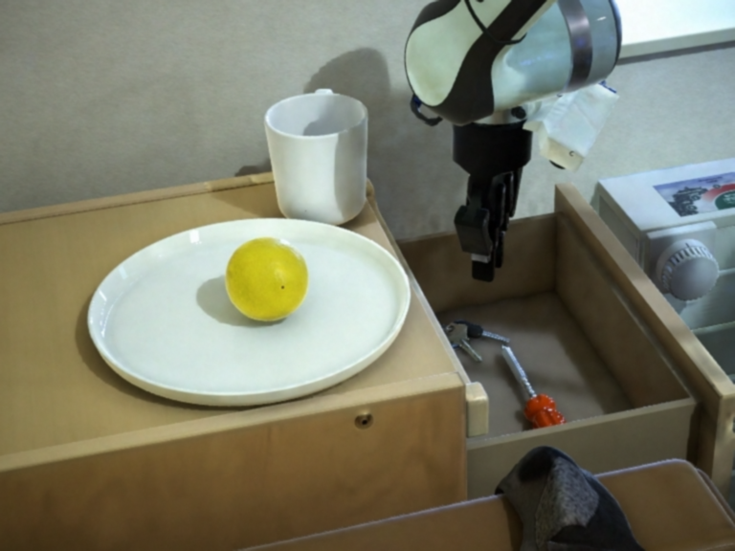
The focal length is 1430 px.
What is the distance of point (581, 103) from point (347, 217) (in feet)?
0.771

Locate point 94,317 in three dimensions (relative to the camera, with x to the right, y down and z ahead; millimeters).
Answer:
(-223, 34, 1168)

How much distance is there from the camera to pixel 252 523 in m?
1.112

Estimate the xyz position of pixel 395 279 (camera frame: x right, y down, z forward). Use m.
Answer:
(0.024, 0.004, 1.205)

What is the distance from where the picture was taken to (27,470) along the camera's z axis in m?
1.034

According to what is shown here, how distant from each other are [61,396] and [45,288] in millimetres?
165

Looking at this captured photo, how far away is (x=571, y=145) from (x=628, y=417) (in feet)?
0.782

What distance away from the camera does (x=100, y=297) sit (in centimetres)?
119.4

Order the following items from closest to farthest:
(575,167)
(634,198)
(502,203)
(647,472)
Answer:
1. (647,472)
2. (575,167)
3. (502,203)
4. (634,198)

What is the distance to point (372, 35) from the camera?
146.7 centimetres

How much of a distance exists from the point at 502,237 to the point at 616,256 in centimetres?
11.1

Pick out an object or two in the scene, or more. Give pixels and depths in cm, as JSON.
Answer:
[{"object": "keys", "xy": [462, 340], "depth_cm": 143.4}, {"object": "screwdriver", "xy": [545, 413], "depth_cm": 130.1}, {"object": "white mug", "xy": [314, 165], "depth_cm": 125.8}, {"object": "yellow lemon", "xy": [255, 266], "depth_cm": 113.3}]

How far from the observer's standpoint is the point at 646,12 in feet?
5.244

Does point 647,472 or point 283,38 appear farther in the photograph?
point 283,38

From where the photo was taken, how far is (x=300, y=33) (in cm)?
144.6

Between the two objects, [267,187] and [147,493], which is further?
[267,187]

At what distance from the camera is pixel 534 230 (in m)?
1.470

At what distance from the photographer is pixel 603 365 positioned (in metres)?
1.402
